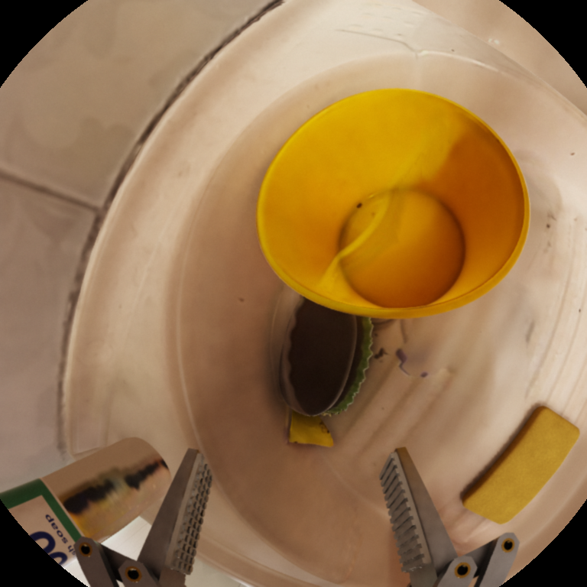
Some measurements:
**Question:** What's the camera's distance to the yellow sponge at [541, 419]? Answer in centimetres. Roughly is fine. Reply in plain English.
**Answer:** That's 11 cm.

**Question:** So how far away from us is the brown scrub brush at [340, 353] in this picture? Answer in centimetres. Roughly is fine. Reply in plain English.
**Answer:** About 19 cm from the camera.

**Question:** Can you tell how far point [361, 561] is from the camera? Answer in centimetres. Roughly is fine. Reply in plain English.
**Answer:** The depth is 12 cm.

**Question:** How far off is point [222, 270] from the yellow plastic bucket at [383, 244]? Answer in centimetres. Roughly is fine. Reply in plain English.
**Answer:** That's roughly 15 cm.

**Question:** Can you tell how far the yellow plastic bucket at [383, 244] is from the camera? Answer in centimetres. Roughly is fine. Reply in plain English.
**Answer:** Maybe 22 cm.

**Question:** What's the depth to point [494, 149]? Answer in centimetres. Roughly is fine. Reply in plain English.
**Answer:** Looks like 9 cm.

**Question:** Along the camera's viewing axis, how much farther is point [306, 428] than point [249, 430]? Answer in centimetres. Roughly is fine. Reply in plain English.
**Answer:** 4 cm farther.

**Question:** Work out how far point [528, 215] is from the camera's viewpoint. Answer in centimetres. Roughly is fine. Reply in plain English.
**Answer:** Approximately 8 cm.

